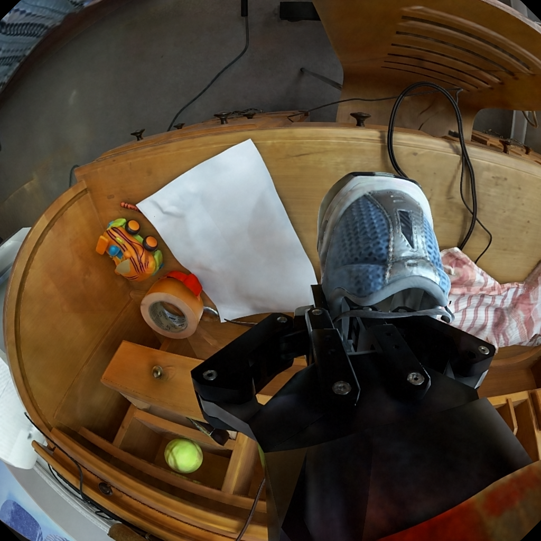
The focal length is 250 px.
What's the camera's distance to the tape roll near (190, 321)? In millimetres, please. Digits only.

449

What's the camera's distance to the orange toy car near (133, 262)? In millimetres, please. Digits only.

378

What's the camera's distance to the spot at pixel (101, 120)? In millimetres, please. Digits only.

957

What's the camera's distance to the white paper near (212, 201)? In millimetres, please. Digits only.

342

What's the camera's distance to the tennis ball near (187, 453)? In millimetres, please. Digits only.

308

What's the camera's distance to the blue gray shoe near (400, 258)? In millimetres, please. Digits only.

100

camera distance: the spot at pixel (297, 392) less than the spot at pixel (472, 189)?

Yes.

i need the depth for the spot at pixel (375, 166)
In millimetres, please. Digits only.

268

